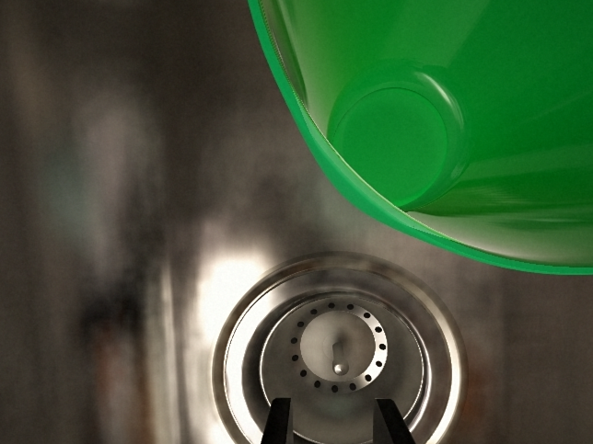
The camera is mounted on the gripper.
**The spot at pixel (x=143, y=3): how do the jaws need to move on all three axes to get there?**
7.6 cm to the left, then 16.1 cm up, then 2.7 cm forward

**State the distance between the gripper fingertips and the spot at pixel (x=560, y=335).**
11.2 cm

**How far is the spot at pixel (x=367, y=356) from the end effector fingertips?**
6.4 cm

